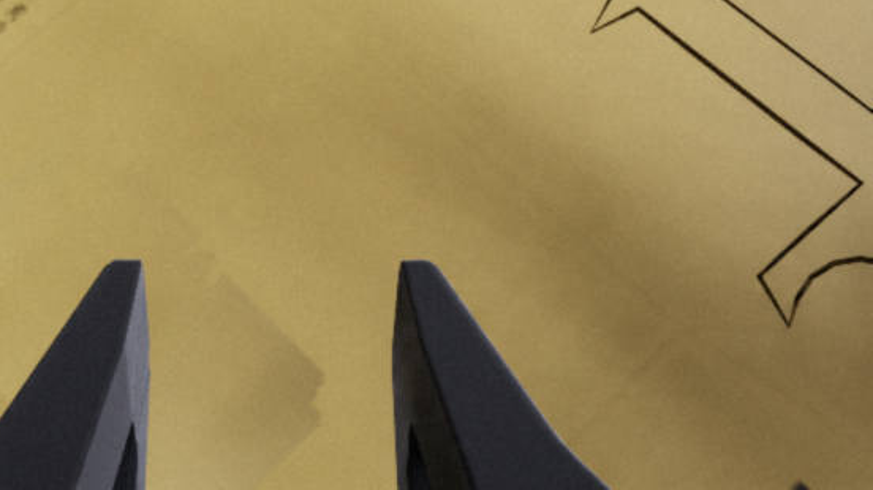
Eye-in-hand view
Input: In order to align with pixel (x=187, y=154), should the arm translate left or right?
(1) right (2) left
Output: (2) left
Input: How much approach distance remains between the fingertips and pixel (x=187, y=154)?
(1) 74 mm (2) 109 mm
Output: (2) 109 mm
